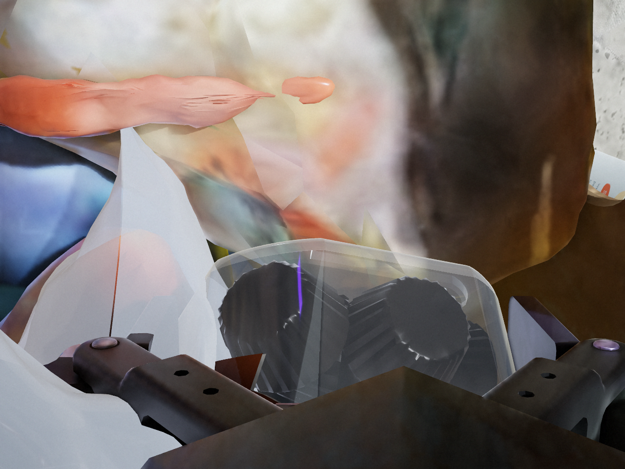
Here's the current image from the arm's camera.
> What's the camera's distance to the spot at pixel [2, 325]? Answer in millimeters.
189 mm
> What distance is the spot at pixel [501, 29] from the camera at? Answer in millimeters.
182 mm
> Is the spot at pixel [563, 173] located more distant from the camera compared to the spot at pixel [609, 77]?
No
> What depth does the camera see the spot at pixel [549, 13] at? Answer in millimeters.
184 mm
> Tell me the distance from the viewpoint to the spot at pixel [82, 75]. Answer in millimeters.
188 mm
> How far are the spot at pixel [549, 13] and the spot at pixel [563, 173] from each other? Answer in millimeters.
48 mm
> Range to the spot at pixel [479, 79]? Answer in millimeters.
185 mm
